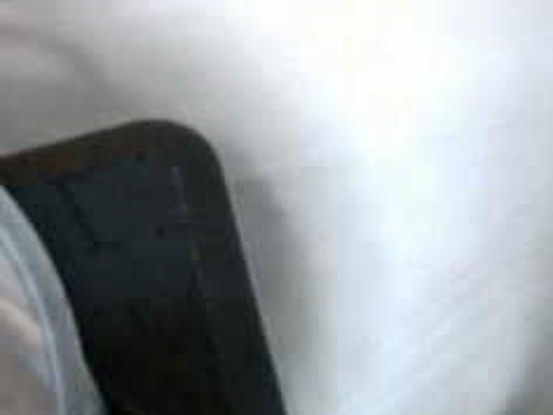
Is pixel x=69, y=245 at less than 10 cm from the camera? nope
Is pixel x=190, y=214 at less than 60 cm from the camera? yep
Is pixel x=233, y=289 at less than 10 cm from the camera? nope
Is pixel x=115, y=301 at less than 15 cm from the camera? nope
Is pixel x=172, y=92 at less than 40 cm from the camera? yep
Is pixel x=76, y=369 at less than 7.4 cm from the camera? nope
